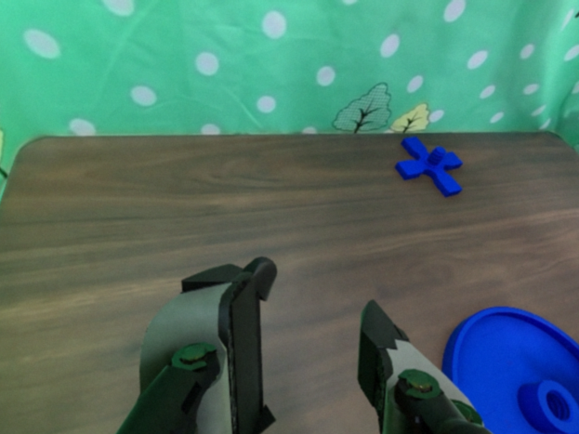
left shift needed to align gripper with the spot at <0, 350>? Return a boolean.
True
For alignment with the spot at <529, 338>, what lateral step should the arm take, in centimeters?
25.4 centimeters to the right to line up with the spot at <529, 338>.
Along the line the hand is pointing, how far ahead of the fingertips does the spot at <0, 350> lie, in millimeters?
98 millimeters.
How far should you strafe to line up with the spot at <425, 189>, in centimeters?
I'd say 18.2 centimeters to the right.
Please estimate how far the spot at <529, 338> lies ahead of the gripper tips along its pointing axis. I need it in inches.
I'd say 7.6 inches.
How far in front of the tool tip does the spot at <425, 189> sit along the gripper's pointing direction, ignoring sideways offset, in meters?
The spot at <425, 189>: 0.359 meters.
